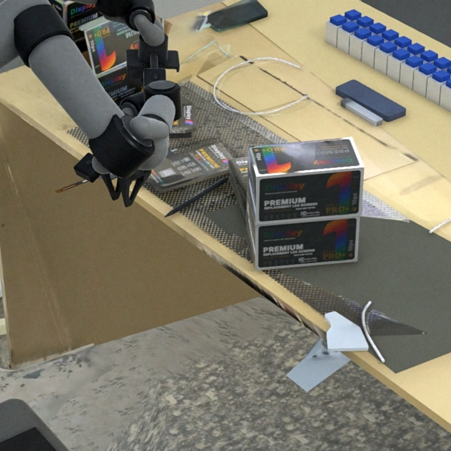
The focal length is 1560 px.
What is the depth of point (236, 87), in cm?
331.6
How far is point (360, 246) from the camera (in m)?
2.853
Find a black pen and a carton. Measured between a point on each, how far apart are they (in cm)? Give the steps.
Black pen: pixel (194, 198), depth: about 295.2 cm
Carton: pixel (313, 181), depth: about 269.0 cm
Difference across the image: about 22.4 cm
Depth difference = 295.2 - 269.0 = 26.2 cm
Distance = sqrt(difference across the image^2 + depth difference^2) = sqrt(22.4^2 + 26.2^2) = 34.5 cm
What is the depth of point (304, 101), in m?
3.272
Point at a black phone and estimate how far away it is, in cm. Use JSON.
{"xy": [252, 9], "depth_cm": 358.8}
